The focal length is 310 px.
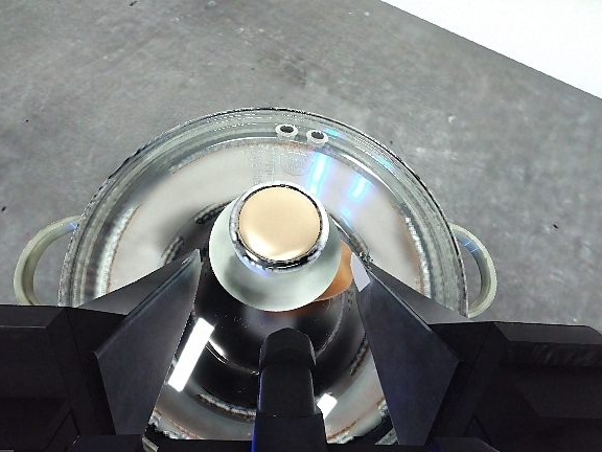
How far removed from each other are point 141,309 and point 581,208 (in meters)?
0.52

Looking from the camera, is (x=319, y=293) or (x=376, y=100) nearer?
(x=319, y=293)

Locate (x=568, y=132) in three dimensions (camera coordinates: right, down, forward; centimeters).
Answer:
(38.5, -13.5, 46.3)

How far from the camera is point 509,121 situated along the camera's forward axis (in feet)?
1.51

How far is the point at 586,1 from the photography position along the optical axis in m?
0.44

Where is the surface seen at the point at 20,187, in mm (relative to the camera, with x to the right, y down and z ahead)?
(-308, -42, 329)

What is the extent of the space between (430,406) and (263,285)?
0.09 m

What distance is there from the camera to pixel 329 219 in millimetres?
173

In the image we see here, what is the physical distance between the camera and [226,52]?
0.45m

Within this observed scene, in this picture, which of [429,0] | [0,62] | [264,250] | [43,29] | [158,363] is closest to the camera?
[158,363]

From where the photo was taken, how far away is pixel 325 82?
45.2 cm

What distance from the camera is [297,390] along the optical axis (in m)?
0.04

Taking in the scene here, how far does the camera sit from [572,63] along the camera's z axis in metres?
0.50

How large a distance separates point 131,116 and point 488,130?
1.585 feet

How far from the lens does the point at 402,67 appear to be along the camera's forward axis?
1.587ft

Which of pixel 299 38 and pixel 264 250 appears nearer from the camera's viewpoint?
pixel 264 250

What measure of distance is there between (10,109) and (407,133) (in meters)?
0.51
